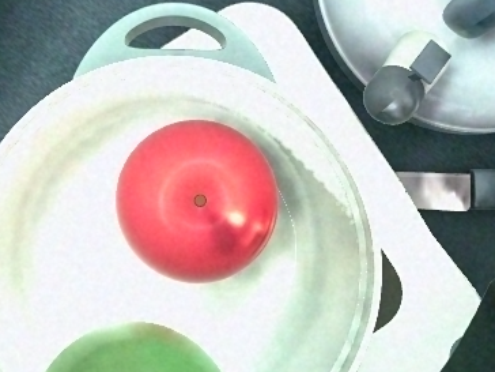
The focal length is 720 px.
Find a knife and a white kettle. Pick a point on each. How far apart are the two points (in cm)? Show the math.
Knife: at (467, 196), depth ≈ 28.5 cm
White kettle: at (467, 75), depth ≈ 24.7 cm
Difference in the image plane ≈ 4.8 cm
Depth difference = 28.5 - 24.7 = 3.8 cm
Total distance = √(difference in the image plane² + depth difference²) = √(4.8² + 3.8²) = 6.1 cm
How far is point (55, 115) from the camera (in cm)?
21.3
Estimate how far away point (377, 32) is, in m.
0.258
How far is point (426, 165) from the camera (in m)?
0.293
